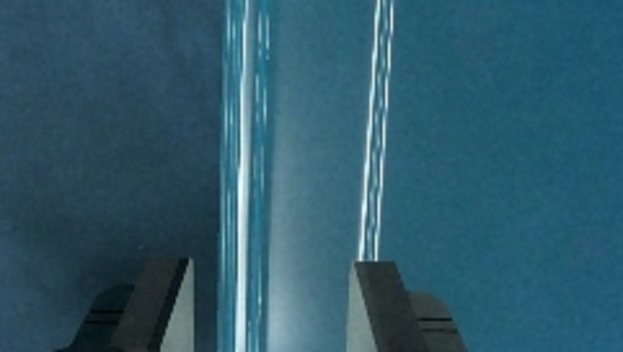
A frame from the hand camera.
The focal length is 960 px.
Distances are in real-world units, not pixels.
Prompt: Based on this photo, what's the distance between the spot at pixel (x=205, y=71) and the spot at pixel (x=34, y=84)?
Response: 2.8 cm

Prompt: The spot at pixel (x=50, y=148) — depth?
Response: 15.9 cm

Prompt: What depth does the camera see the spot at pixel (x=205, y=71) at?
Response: 15.6 cm

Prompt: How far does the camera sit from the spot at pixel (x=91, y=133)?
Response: 15.8 cm

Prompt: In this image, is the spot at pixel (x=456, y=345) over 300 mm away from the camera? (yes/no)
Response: no

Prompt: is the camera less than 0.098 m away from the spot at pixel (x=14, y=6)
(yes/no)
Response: no

